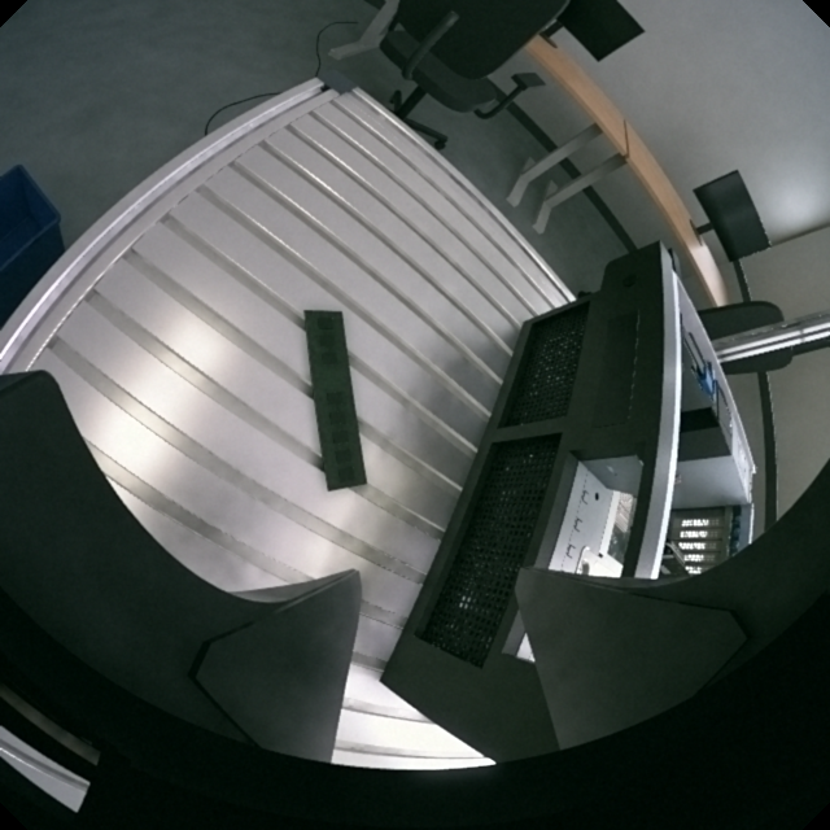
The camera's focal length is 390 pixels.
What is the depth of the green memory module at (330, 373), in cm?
29.0
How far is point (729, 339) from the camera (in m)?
0.515
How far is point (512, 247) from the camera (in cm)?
44.4
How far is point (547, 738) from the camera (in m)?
0.142
